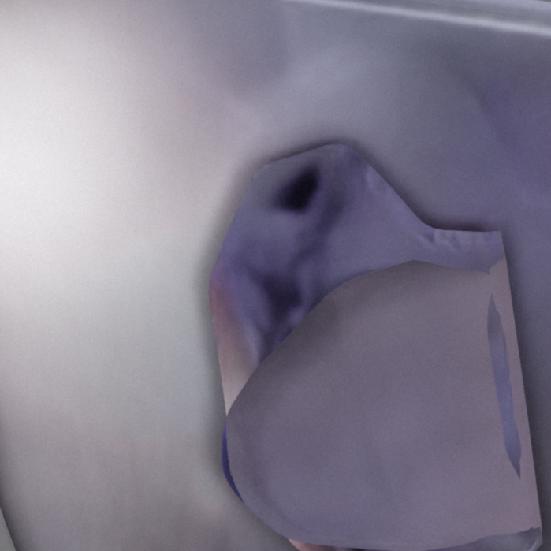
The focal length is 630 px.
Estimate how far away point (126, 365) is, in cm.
19.1
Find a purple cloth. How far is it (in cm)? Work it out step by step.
Pixel: (429, 463)
Edge pixels: (223, 396), (520, 359)
Size in the image = √((520 - 223)² + (396 - 359)²) = 299 px
True size ≈ 8.7 cm
Distance = focal length · true size / size in the image = 630 · 8.7 / 299 = 18.3 cm
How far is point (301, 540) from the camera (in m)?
0.223
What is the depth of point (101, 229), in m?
0.166
